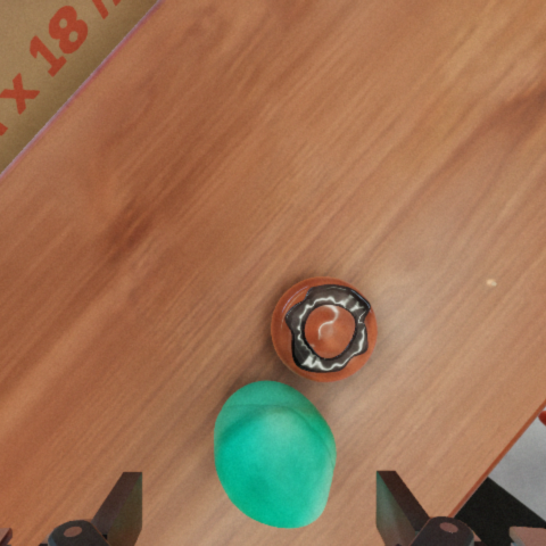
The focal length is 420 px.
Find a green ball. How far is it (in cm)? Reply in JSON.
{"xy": [269, 460], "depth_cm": 19.5}
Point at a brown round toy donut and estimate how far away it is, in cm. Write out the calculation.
Pixel: (304, 333)
Endpoints: (286, 291), (362, 367)
Size in pixels = √((362 − 286)² + (367 − 291)²) = 107 px
Actual size ≈ 5.9 cm
Distance from the camera = focal length × actual size / size in pixels = 420 × 5.9 / 107 = 23.2 cm
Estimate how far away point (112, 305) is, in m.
0.256
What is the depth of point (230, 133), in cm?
26.0
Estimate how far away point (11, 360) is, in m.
0.254
